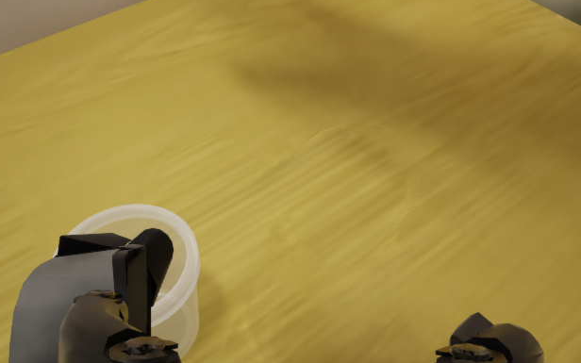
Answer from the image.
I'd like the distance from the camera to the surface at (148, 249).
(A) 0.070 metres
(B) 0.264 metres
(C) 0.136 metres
(C) 0.136 metres

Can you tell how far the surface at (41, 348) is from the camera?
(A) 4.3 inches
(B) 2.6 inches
(A) 4.3 inches

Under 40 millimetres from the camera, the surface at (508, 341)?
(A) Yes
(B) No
(B) No

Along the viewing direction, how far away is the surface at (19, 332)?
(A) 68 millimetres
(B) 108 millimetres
(B) 108 millimetres

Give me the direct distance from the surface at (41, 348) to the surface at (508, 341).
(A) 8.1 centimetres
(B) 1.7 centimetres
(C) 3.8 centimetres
(A) 8.1 centimetres

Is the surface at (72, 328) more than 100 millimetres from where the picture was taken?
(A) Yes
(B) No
(B) No

